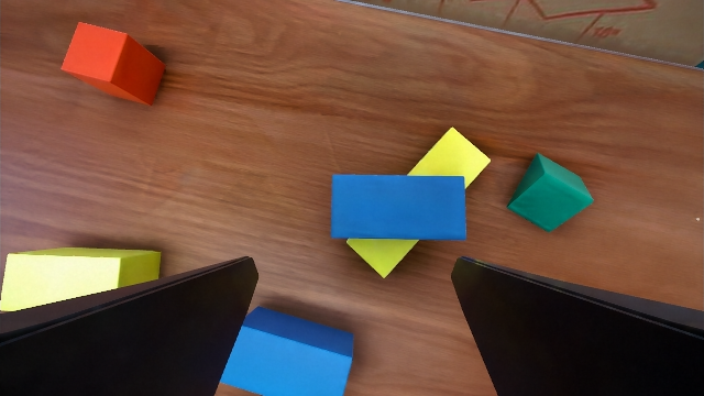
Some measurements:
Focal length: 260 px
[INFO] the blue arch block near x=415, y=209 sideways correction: Right: 0.027 m
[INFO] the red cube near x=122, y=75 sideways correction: Left: 0.130 m
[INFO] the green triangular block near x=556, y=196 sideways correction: Right: 0.111 m
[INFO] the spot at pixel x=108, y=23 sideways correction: Left: 0.166 m
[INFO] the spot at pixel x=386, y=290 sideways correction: Right: 0.020 m
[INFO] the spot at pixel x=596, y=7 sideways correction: Right: 0.155 m
